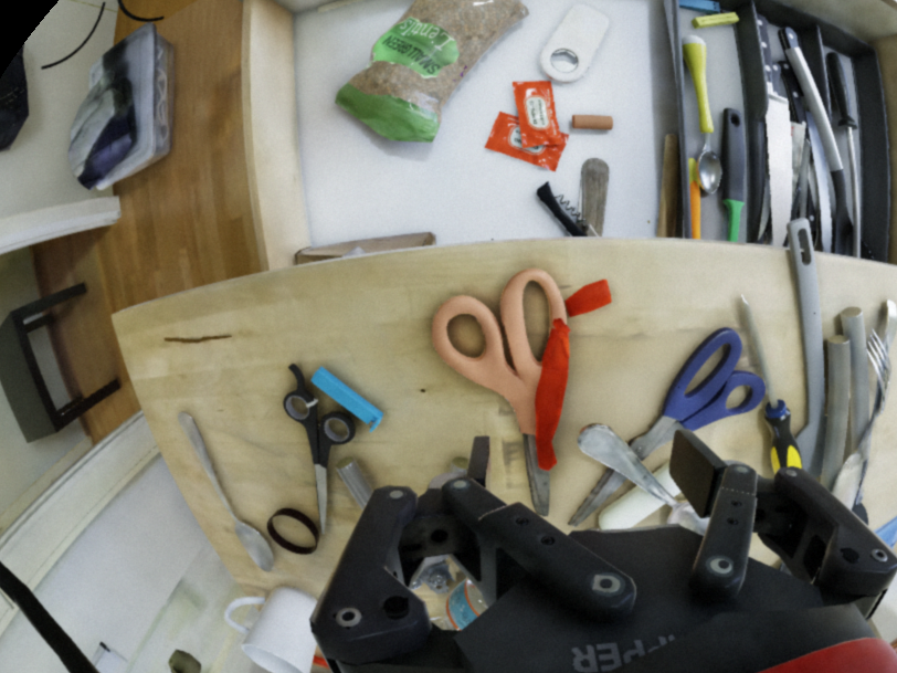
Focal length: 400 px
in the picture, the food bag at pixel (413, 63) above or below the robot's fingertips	Above.
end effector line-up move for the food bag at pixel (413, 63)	Left 11.7 cm, up 28.0 cm.
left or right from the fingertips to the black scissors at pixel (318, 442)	Left.
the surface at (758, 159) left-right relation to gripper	Right.
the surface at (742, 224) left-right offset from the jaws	Right 24.6 cm.
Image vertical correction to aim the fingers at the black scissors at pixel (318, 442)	Down.
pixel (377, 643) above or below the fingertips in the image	Below.
